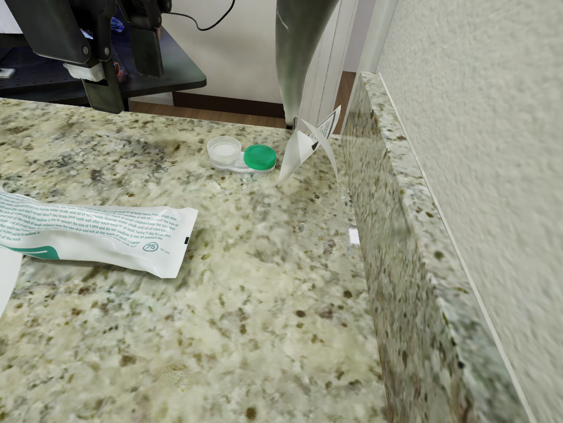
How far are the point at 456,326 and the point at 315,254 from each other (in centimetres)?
12.0

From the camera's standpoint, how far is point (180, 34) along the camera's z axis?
1.677 metres

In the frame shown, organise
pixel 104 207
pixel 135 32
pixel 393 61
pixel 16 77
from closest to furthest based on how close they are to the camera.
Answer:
pixel 104 207, pixel 135 32, pixel 393 61, pixel 16 77

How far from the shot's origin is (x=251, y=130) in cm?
34.4

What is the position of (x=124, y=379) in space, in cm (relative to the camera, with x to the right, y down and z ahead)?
(-8.4, 9.0, 16.3)

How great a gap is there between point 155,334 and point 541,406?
7.06 inches

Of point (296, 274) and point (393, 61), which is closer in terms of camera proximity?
point (296, 274)

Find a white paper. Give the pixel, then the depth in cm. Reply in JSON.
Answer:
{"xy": [296, 156], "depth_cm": 21.1}

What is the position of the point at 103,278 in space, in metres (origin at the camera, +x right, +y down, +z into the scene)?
(-0.119, 0.044, 0.202)

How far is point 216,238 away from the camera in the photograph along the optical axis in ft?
0.767

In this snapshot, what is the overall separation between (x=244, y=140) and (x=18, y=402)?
0.863 feet

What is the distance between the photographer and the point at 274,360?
177mm

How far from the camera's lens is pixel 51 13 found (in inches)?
5.81

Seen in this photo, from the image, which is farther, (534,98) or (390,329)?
(390,329)

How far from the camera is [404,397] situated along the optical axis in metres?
0.149

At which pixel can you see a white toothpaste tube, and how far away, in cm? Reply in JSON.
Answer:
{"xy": [26, 223], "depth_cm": 19.0}

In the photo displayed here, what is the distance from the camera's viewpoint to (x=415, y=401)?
0.455ft

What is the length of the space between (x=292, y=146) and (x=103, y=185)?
0.171m

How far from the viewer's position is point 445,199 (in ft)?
0.539
